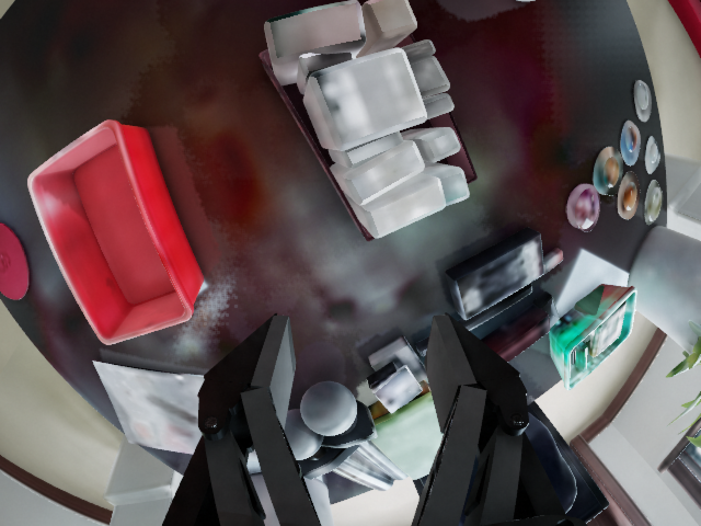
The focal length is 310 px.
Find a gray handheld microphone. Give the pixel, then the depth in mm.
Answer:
(341,412), 255 mm

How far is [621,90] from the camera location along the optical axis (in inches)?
9.55

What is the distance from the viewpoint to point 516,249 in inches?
10.38

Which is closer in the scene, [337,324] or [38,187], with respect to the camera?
[38,187]

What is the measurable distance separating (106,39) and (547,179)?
426 millimetres

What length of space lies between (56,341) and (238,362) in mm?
331

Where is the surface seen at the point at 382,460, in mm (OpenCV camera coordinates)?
(39, 238, 322)

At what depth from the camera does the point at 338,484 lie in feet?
1.304

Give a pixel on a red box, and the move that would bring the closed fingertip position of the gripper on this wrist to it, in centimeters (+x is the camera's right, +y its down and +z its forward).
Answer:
(113,238), offset (-20.5, -5.1, 8.5)

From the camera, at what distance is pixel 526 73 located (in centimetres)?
22.3

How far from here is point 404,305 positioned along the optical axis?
11.36 inches

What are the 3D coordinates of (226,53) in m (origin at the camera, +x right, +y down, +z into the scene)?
(-0.092, -0.155, 0.181)

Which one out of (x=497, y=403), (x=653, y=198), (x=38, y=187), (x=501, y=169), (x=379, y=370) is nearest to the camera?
(x=497, y=403)

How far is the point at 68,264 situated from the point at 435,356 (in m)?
0.253

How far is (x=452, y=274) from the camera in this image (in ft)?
0.884

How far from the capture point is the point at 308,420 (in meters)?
0.257

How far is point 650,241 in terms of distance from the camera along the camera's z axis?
12.72 inches

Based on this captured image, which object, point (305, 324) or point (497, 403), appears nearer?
point (497, 403)

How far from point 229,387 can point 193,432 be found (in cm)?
31.4
